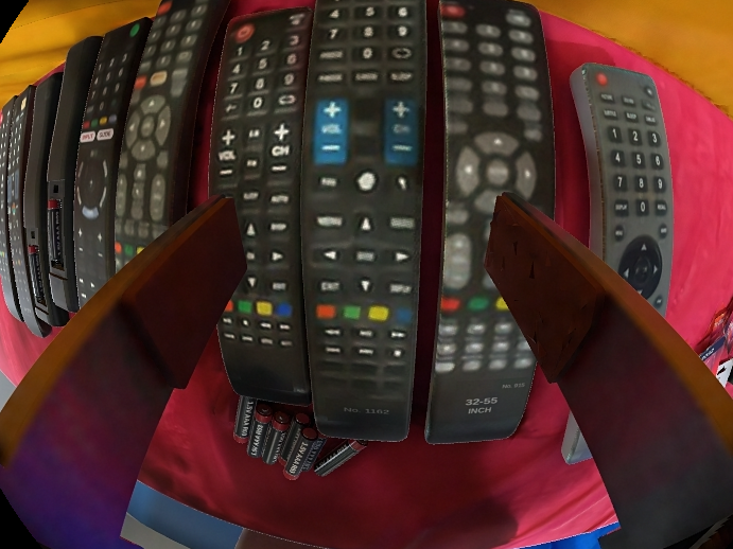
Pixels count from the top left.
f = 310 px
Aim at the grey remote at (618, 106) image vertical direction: Up.
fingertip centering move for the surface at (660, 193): Right 5.2 inches; up 0.4 inches.
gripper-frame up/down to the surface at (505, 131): Up 0.9 inches.
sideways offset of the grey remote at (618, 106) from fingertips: Right 4.2 inches.
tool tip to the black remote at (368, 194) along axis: 1.3 inches.
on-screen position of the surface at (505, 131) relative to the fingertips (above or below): Above.
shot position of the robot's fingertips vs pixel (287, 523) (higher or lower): Higher.
